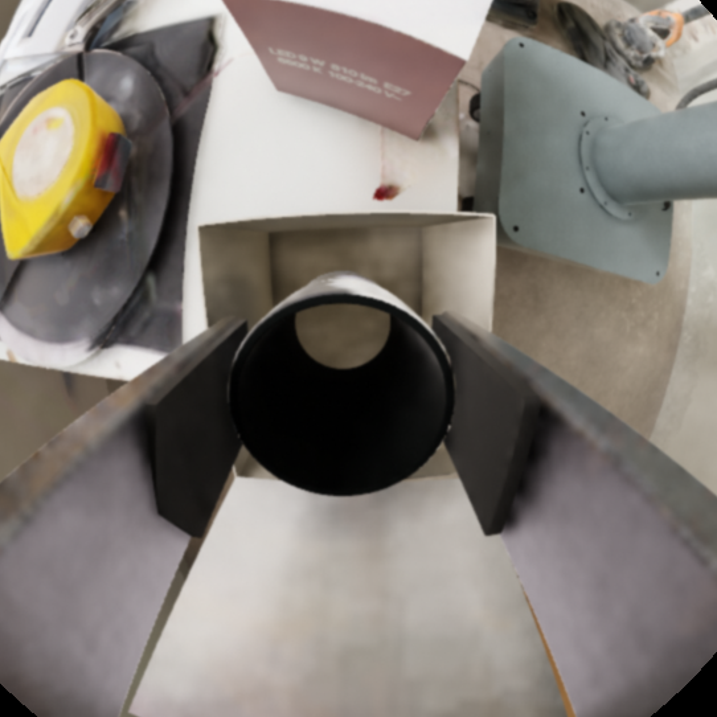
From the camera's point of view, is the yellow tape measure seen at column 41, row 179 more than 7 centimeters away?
Yes.
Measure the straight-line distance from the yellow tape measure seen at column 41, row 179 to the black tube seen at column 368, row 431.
19 centimeters.
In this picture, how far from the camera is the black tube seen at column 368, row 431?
10 centimeters.
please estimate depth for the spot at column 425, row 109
11 centimeters.
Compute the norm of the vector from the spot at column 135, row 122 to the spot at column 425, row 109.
16 centimeters.
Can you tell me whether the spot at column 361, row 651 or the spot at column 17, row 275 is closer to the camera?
The spot at column 361, row 651.
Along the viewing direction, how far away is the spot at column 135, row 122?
13 centimeters.
